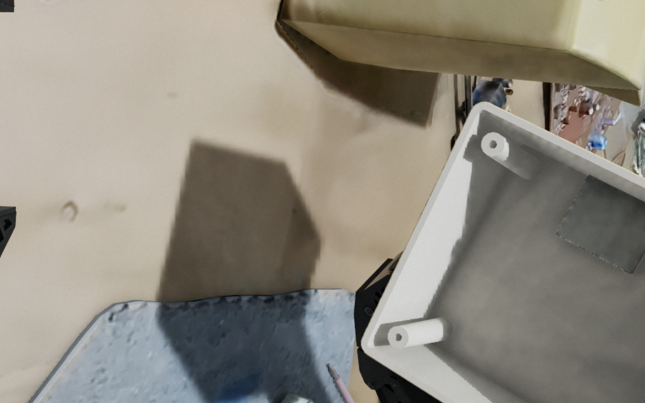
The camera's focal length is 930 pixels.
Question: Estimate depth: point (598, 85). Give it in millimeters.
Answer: Maybe 451 millimeters.

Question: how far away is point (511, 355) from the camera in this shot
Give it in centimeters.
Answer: Estimated at 35.4 centimeters.

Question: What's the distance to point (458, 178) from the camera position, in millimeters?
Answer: The depth is 312 millimeters.

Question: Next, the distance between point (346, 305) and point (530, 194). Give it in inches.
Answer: Close to 8.8 inches.

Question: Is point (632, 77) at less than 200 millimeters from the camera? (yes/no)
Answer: No

